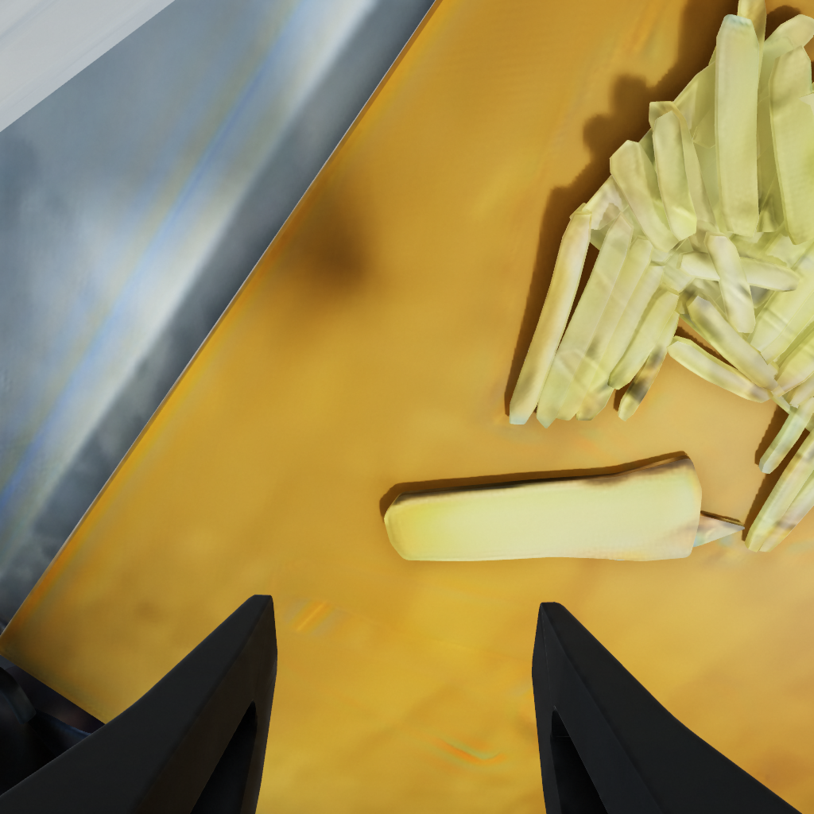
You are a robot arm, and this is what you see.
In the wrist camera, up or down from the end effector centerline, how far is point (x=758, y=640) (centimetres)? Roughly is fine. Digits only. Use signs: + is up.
-6

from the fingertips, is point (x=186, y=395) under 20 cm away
Yes.

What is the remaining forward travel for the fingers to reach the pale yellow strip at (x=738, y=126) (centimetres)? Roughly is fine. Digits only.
6

